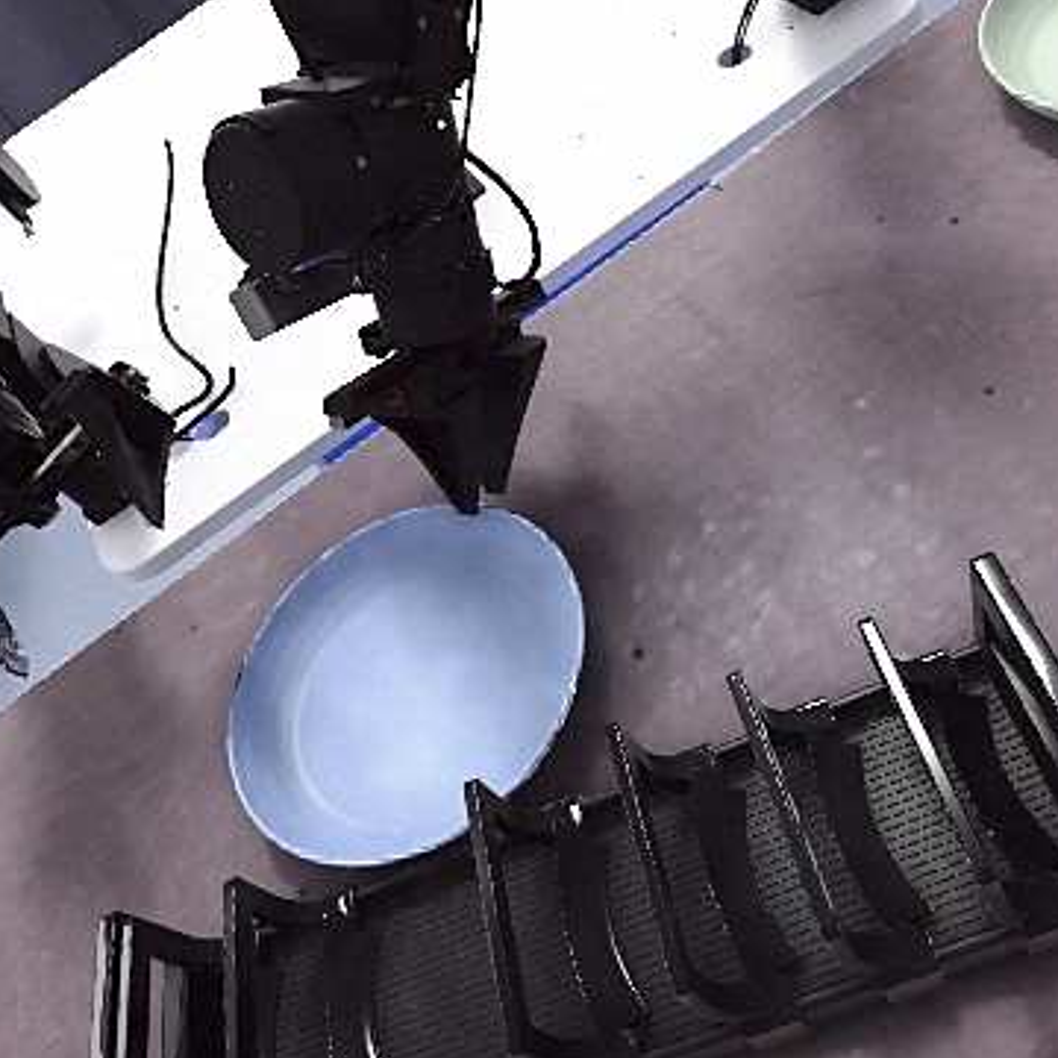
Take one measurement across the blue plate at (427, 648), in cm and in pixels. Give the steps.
Real size: about 19.8 cm
Opposite edges: (261, 831), (552, 540)
Size in the image = sqrt((552 - 261)^2 + (831 - 540)^2) = 412 px
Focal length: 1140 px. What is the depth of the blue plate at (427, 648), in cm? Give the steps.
Distance from the camera = focal length * real size / size in the image = 1140 * 19.8 / 412 = 54.8 cm
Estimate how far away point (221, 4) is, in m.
1.199
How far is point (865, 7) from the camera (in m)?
0.771
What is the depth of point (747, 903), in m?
0.447
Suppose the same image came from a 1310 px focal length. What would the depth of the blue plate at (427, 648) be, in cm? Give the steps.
Distance from the camera = focal length * real size / size in the image = 1310 * 19.8 / 412 = 63.0 cm
